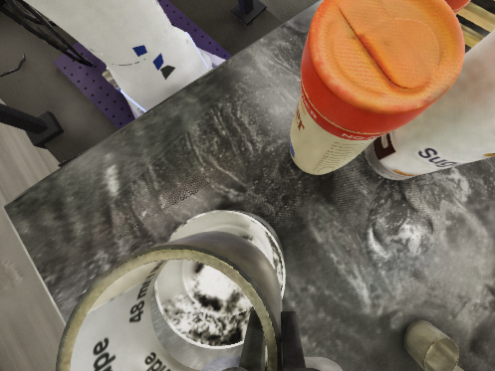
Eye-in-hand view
What's the distance from my viewpoint to the measuring cup at pixel (437, 357)? Use centimetres. No need to be exact. Roughly 21 cm from the viewpoint.
You're looking through the wrist camera. How would you move to aim straight at the measuring cup at pixel (437, 357)? Use centimetres. No need to be exact. Go 17 cm right and 10 cm down.
